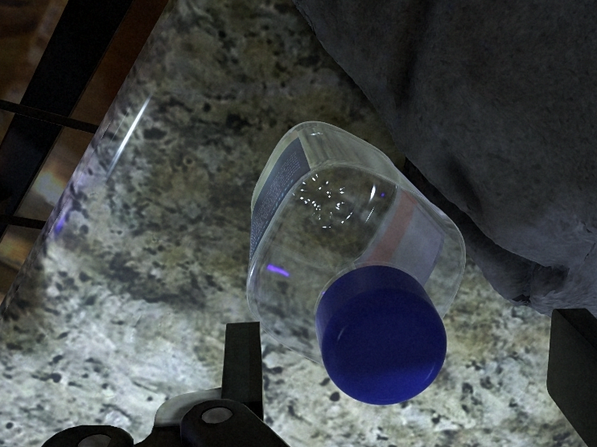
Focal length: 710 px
### Give the range difference of the surface at (72, 342) relative to the surface at (461, 112).
Options: 0.063 m | 0.044 m | 0.031 m | 0.091 m
0.091 m

### I need to know which is nearer the camera, the surface at (249, 407) or the surface at (309, 47).
Options: the surface at (309, 47) | the surface at (249, 407)
the surface at (249, 407)

### How far is the surface at (516, 100) from me, looking through this camera?
Options: 0.129 m | 0.261 m
0.261 m

### How far is the surface at (309, 47) away from the surface at (461, 112)?
Options: 0.332 m | 0.173 m | 0.090 m | 0.638 m
0.090 m

### What depth does the camera see the surface at (468, 420) at?
Options: 0.379 m | 0.676 m | 1.206 m
0.379 m

### What's the distance from my viewpoint to the surface at (217, 370)?
Options: 0.190 m | 0.363 m | 0.099 m
0.363 m

